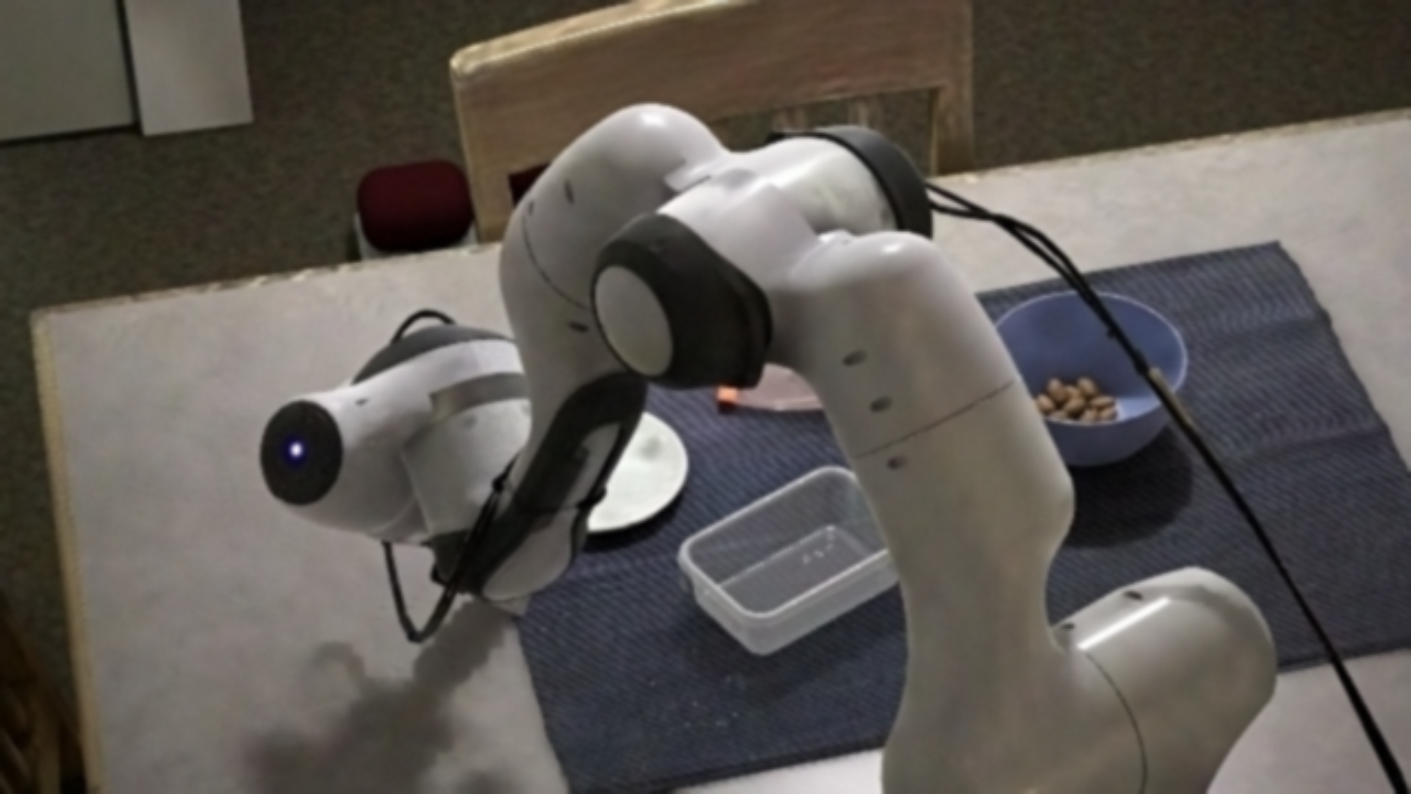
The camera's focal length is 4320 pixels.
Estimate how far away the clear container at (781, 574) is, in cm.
317.8
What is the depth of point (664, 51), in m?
3.429
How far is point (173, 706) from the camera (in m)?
3.029
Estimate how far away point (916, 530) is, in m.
2.418
